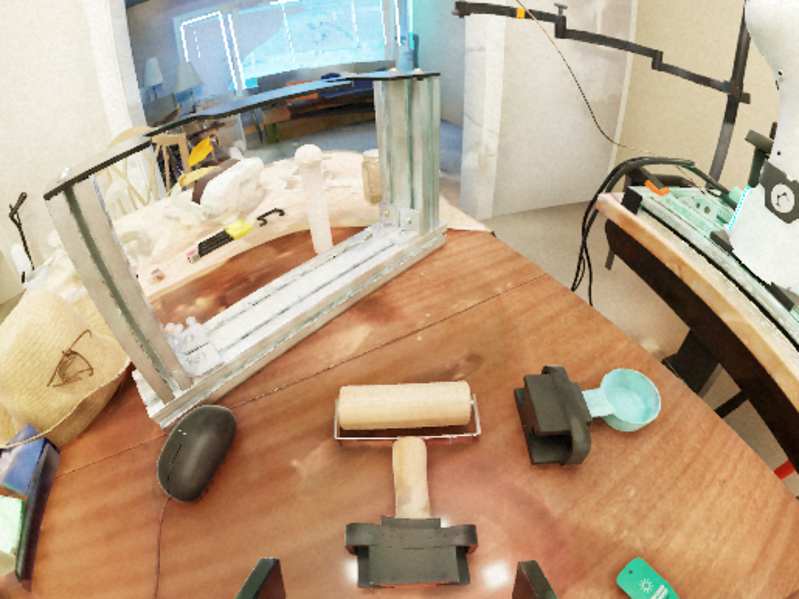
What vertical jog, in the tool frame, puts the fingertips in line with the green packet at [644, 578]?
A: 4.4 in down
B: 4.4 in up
A
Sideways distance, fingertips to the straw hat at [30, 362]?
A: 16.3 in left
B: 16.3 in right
A
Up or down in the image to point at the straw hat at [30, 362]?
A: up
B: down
A
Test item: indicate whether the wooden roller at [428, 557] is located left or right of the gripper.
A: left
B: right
B
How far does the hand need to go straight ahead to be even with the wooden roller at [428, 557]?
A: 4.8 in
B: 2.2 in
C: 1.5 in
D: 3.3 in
D
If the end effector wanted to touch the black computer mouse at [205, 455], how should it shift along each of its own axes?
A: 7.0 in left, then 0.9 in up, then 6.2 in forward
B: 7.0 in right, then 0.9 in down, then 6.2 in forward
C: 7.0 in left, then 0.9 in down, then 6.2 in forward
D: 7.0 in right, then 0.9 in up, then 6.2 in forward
C
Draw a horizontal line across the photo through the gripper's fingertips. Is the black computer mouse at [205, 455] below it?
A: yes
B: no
B
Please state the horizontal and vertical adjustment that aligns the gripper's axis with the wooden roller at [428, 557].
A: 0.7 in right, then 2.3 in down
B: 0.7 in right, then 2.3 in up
A
